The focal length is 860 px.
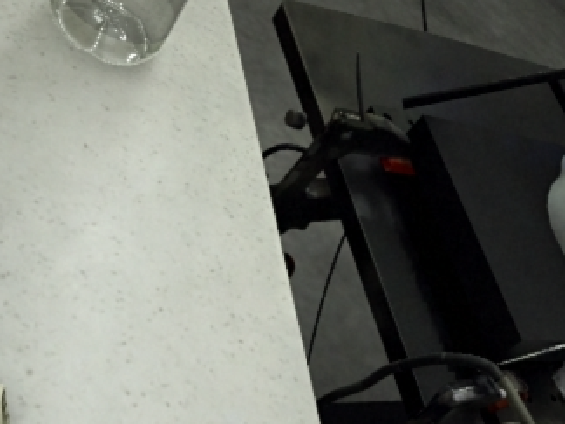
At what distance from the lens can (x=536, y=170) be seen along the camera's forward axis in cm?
67.4

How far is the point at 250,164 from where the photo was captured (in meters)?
0.521

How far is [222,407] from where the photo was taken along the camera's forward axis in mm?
403

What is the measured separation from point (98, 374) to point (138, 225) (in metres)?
0.093

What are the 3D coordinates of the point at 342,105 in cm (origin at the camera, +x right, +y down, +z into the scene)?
(4.8, -8.5, 69.8)

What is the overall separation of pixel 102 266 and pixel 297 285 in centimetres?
132.7

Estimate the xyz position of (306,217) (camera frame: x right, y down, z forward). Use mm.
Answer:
(19, 5, 679)

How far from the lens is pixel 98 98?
0.489 metres

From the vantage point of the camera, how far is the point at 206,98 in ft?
1.764

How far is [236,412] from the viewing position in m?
0.405

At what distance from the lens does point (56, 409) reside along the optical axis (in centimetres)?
36.1

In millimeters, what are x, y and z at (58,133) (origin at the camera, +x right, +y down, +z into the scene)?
(-117, -41, 458)

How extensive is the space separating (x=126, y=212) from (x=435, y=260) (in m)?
0.256

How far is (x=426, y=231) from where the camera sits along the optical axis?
63.1cm

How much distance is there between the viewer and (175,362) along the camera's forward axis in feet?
1.332
